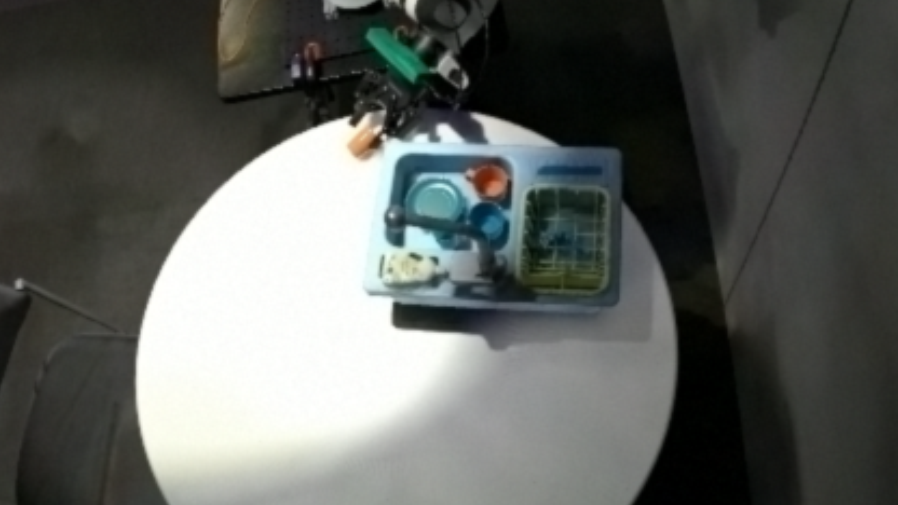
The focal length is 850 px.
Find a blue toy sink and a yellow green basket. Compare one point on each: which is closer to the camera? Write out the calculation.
Blue toy sink: pixel (400, 162), depth ≈ 140.6 cm
Yellow green basket: pixel (542, 279), depth ≈ 126.7 cm
Comparison: 126.7 < 140.6
Answer: yellow green basket
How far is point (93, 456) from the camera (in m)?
1.573
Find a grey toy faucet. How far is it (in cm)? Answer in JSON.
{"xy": [493, 266], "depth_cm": 123.2}
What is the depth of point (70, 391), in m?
1.652
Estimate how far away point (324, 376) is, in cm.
132.4
